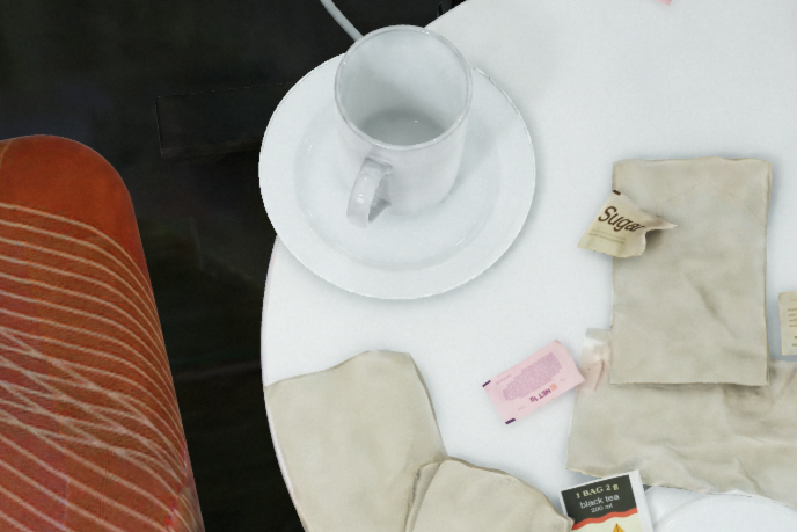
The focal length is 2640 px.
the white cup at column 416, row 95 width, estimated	0.09 meters.
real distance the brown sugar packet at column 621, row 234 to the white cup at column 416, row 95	0.17 meters.
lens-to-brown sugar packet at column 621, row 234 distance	1.81 meters.
